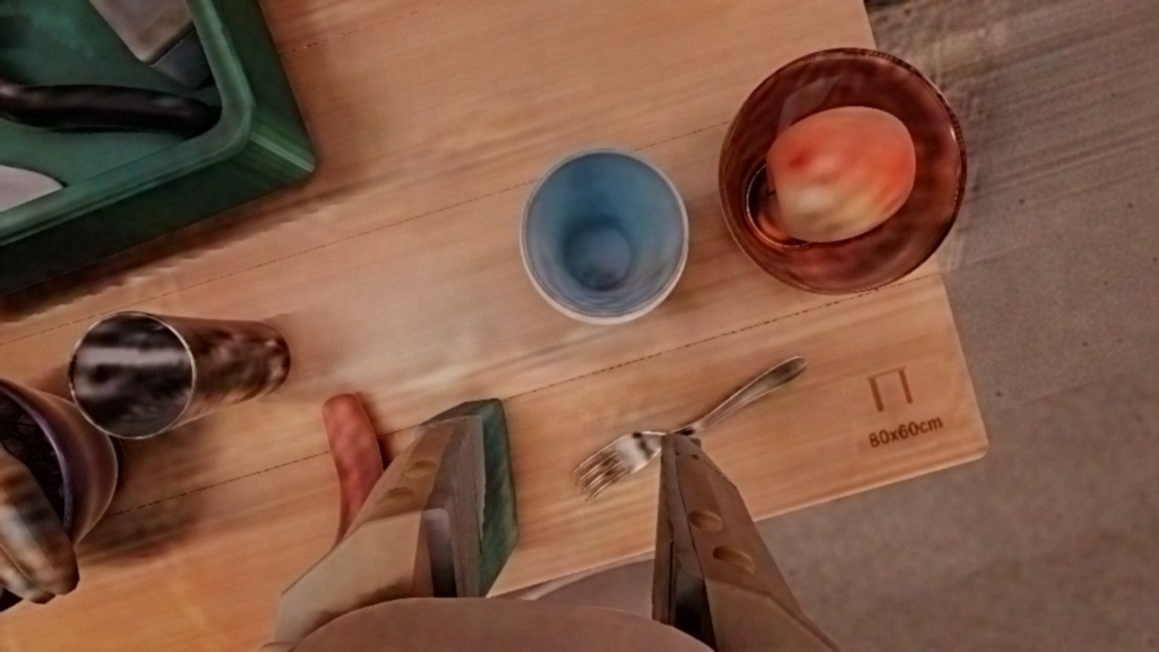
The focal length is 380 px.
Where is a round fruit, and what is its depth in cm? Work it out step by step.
Location: (861, 186)
Opposite edges: (820, 112), (860, 234)
Size in pixels = sqrt((860 - 820)^2 + (234 - 112)^2) = 128 px
Actual size ≈ 7.5 cm
Depth = focal length * actual size / size in pixels = 380 * 7.5 / 128 = 22.3 cm
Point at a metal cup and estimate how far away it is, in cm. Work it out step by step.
Location: (120, 380)
Opposite edges: (179, 316), (179, 425)
Size in pixels = 425 - 316 = 109 px
Actual size ≈ 6.3 cm
Depth = focal length * actual size / size in pixels = 380 * 6.3 / 109 = 22.0 cm
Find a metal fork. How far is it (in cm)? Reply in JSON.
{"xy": [644, 442], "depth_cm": 28.6}
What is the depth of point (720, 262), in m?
0.286
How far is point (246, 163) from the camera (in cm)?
24.2
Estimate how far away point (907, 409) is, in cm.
28.7
